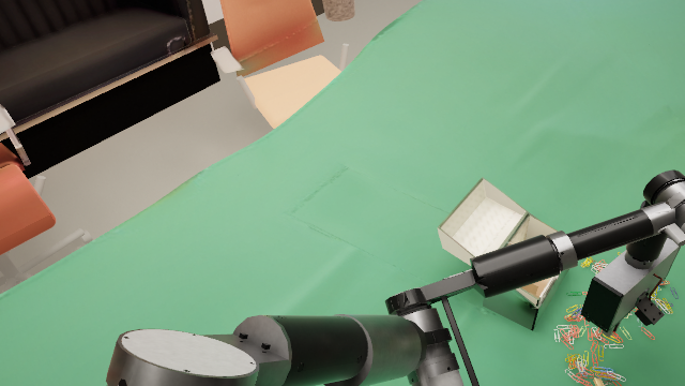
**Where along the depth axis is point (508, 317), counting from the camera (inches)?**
roughly 37.1 in

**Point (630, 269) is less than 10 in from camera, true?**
nope

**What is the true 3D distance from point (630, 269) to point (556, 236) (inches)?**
roughly 7.1 in

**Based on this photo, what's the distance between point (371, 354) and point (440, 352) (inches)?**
roughly 7.4 in

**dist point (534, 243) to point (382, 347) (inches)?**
roughly 10.4 in

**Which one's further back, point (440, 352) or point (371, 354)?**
point (440, 352)

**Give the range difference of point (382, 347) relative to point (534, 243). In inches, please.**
roughly -6.2 in

